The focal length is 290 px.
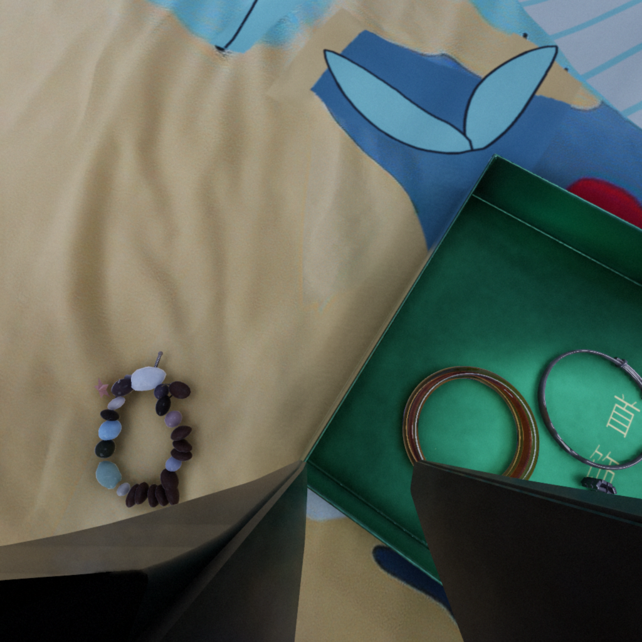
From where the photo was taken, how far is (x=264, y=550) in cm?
2.9

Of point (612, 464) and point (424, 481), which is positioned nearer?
point (424, 481)

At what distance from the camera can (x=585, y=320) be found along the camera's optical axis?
0.18m

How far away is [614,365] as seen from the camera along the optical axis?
0.18 metres

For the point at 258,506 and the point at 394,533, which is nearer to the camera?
the point at 258,506

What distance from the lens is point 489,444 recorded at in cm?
16.8

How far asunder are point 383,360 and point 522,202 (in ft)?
0.46

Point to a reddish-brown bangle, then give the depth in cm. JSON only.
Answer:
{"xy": [516, 400], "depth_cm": 16.1}

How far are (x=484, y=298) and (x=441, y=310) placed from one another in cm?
3.0

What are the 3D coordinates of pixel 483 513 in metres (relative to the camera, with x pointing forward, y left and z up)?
(0.047, -0.027, -0.032)

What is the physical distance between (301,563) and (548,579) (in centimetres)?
5.0

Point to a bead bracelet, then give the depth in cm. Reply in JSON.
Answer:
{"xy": [103, 447], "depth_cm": 15.9}

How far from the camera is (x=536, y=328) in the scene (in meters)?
0.18

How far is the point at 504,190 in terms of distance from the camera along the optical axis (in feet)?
0.62

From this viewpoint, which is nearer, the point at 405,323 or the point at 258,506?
the point at 258,506

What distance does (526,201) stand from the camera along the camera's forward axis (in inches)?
7.38

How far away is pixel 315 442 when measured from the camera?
13.8 cm

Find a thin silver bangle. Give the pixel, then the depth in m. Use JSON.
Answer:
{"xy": [619, 364], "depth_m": 0.175}

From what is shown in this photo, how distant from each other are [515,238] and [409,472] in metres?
0.17

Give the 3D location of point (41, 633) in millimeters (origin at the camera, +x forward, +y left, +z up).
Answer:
(16, 16, -18)
